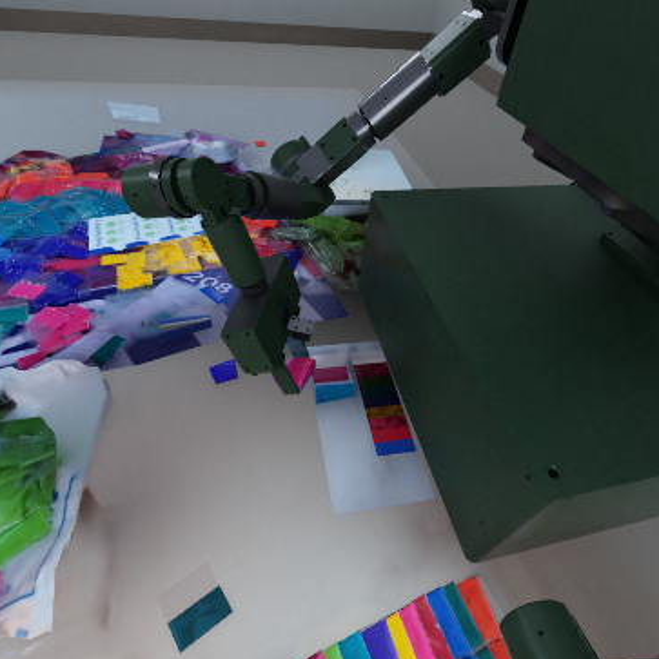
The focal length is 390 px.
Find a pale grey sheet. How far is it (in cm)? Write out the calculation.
Location: (353, 431)
Edges: (319, 431), (406, 417)
Span in pixels = sqrt((406 - 319)^2 + (431 - 417)^2) = 88 px
True span ≈ 14.1 cm
Depth = focal length * true span / span in pixels = 390 * 14.1 / 88 = 62.5 cm
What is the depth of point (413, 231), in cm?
55.0
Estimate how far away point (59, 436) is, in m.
0.554
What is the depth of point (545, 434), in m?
0.343
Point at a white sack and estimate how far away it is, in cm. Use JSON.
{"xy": [29, 580], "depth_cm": 42.7}
